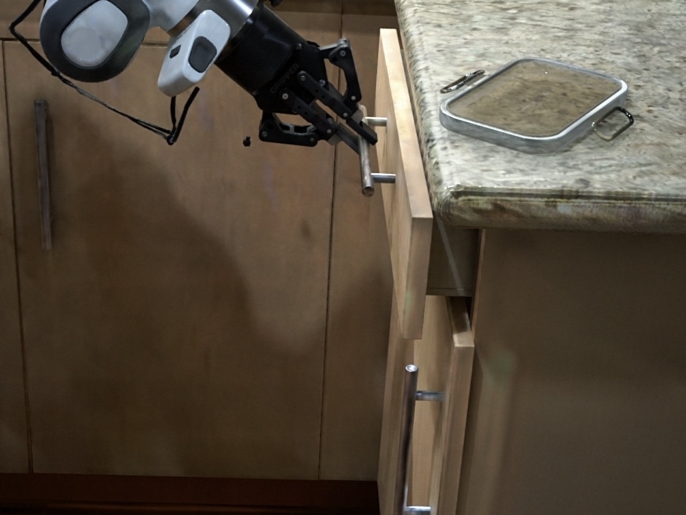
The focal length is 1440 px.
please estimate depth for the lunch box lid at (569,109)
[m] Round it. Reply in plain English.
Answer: About 1.3 meters from the camera.
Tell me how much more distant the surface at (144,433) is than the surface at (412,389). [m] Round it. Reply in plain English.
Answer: My estimate is 0.7 meters.
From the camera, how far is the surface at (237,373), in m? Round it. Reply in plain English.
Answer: Estimated at 1.9 meters.
